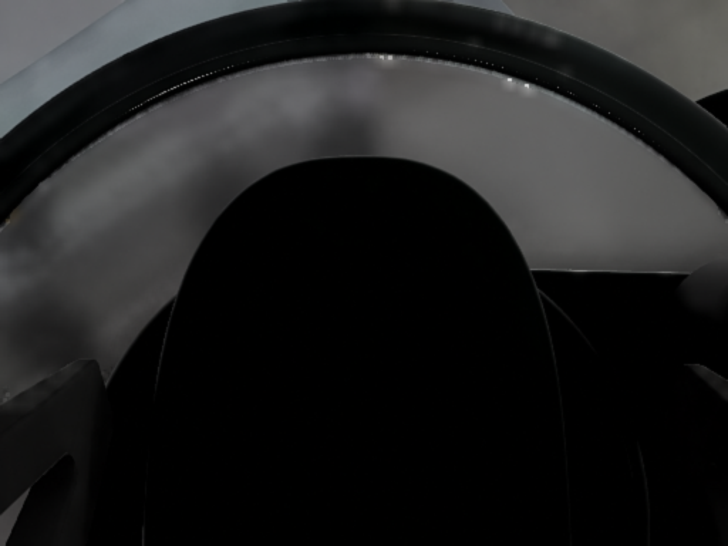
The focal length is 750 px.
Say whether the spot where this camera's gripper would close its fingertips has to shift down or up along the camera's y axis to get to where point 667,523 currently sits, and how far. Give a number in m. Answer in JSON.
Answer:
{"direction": "down", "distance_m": 0.026}

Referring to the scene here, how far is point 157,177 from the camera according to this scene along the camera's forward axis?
0.16 metres

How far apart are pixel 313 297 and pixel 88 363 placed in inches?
1.42

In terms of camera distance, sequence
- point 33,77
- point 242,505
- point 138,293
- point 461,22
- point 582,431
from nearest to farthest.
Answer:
point 242,505 → point 582,431 → point 138,293 → point 461,22 → point 33,77

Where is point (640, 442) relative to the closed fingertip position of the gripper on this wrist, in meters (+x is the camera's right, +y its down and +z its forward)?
(0.048, 0.013, 0.020)

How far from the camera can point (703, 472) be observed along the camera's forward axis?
0.10 meters

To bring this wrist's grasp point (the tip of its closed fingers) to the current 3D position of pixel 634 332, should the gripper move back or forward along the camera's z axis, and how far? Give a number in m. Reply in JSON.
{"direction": "forward", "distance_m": 0.025}

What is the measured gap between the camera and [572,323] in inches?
5.51

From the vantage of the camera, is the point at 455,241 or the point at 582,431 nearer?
the point at 455,241

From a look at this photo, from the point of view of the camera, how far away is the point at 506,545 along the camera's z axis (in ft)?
0.32

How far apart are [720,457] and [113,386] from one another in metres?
0.10

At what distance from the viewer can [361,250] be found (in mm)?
109

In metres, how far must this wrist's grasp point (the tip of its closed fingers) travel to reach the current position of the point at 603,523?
0.05

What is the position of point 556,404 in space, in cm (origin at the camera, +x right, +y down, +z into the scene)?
(2.7, 1.9, 10.5)

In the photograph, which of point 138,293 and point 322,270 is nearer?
point 322,270

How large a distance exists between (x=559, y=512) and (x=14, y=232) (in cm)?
12.7

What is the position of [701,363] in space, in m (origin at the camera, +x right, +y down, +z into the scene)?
(0.059, 0.016, 0.132)

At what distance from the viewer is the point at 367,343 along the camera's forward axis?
104 millimetres

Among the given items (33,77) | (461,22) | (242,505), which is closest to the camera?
(242,505)

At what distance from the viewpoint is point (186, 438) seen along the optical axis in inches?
4.07

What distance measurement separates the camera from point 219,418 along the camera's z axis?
0.10m

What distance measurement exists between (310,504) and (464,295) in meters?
0.04

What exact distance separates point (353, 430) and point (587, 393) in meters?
0.05

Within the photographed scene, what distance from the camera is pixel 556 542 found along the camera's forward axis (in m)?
0.10

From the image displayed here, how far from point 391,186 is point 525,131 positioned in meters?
0.06

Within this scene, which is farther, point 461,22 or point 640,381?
point 461,22

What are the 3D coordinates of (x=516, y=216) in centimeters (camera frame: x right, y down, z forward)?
(3.2, -1.2, 15.8)
